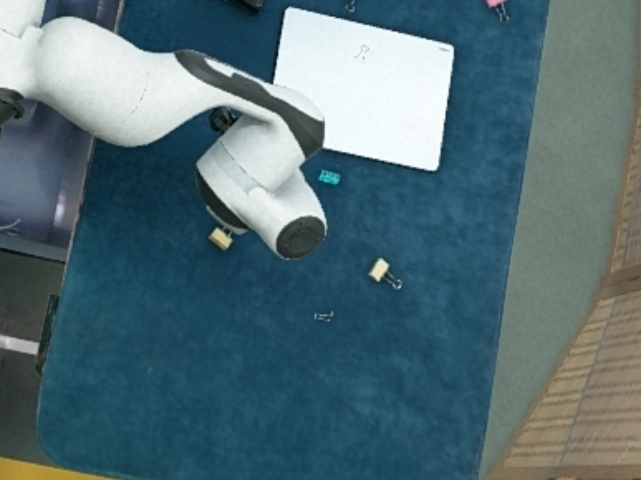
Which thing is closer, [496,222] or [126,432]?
[126,432]

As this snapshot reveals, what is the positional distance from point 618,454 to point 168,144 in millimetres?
988

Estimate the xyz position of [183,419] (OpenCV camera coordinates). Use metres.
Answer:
(-0.212, 0.277, 2.295)

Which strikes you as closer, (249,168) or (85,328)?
(249,168)

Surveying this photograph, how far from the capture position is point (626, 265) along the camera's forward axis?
3.21m

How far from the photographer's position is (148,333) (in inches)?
90.57

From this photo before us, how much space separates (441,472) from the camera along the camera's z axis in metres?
2.39

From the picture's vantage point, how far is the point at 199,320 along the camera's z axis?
2.32 metres

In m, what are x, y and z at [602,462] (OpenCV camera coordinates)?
(0.512, 0.405, 2.695)

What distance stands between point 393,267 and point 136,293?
420 mm

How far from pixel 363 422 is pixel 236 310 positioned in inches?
10.71

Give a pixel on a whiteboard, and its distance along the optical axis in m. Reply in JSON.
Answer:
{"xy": [409, 68], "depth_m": 2.468}

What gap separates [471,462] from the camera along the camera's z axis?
2403 millimetres

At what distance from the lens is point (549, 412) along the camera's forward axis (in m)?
3.10

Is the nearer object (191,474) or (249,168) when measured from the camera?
(249,168)

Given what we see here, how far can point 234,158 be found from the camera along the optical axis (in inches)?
72.24

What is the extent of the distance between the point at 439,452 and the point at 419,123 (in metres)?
0.54

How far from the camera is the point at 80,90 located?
5.235 ft
